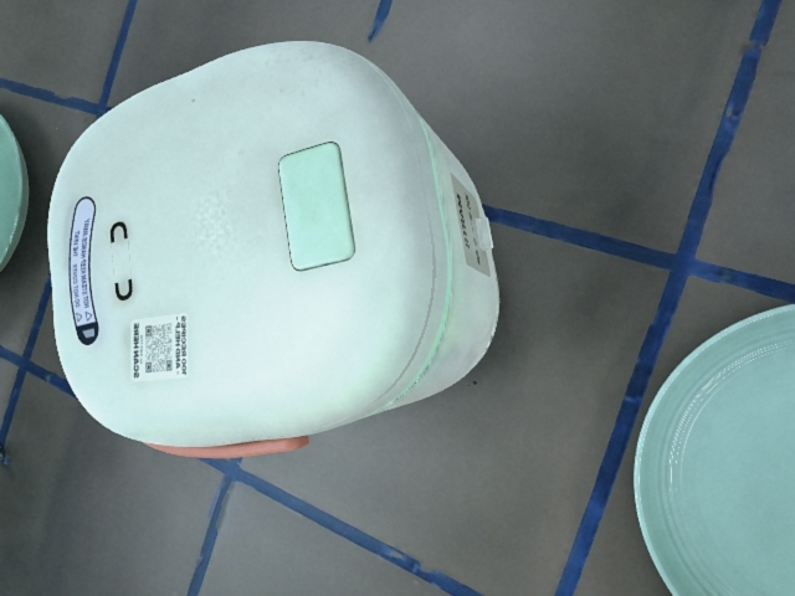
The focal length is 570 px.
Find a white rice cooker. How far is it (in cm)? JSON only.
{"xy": [255, 248], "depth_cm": 21.6}
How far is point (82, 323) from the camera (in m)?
0.245
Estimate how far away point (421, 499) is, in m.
0.379
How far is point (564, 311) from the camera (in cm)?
35.6
